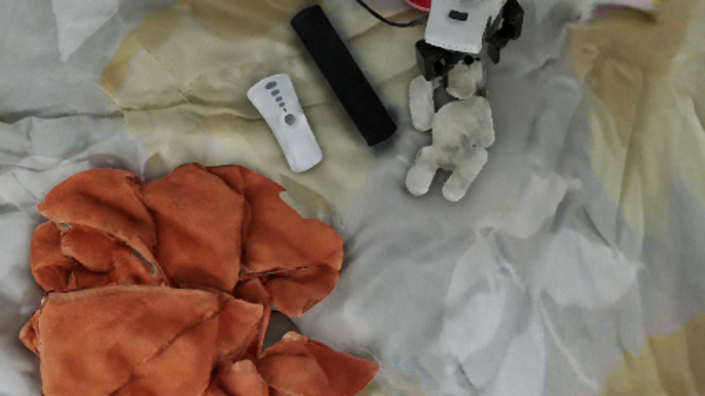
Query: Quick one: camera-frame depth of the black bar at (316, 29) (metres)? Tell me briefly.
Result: 1.143 m or so.
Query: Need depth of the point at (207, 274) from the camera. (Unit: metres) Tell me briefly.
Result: It's 1.079 m away.
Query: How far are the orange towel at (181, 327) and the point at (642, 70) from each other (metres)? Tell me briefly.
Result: About 0.737 m apart.
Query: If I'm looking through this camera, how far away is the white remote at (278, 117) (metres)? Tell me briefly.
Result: It's roughly 1.105 m from the lens.
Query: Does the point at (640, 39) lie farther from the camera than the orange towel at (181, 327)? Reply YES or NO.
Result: YES.
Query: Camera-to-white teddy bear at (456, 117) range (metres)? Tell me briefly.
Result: About 1.112 m.
